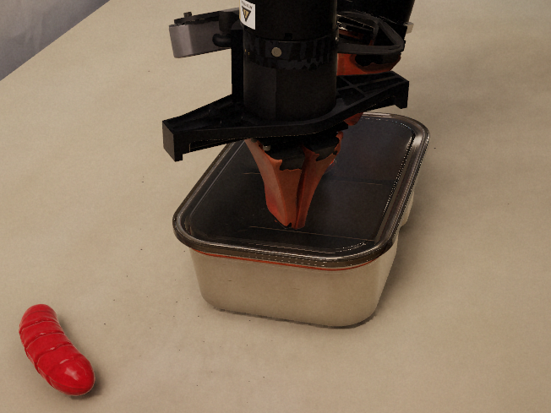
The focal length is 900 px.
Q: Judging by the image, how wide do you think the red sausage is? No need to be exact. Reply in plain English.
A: 3cm or so.
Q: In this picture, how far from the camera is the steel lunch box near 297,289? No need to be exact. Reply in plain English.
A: Around 59cm.
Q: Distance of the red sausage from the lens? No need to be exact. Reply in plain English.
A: About 57cm.
